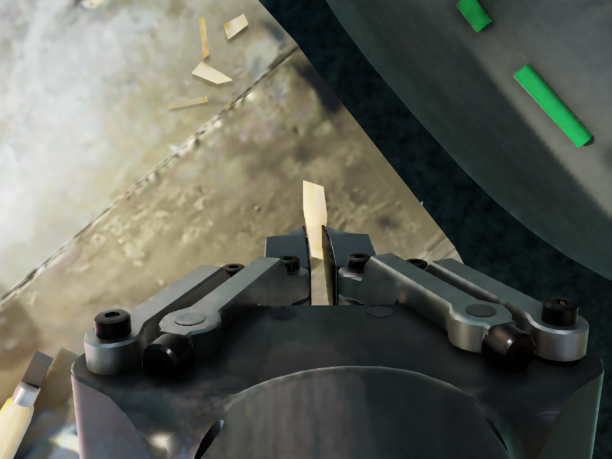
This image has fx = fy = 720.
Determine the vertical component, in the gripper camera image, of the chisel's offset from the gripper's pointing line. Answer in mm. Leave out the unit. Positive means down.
80

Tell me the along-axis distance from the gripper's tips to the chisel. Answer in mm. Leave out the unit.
13

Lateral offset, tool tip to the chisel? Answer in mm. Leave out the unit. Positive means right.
-114

